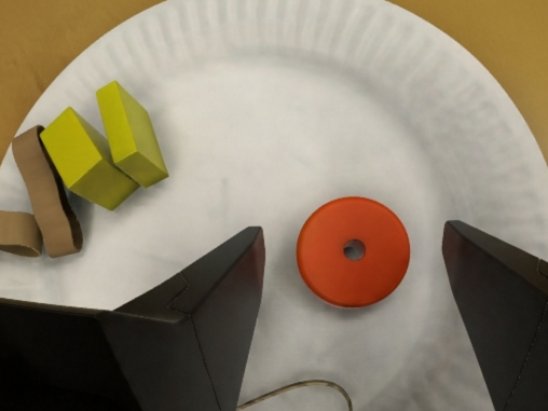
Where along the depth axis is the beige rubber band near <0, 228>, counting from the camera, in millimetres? 126 millimetres
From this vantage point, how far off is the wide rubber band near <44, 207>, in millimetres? 134 millimetres
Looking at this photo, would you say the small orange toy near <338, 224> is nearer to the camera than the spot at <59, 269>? yes
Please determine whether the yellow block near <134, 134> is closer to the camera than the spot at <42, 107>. yes
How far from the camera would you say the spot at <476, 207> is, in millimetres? 126 millimetres
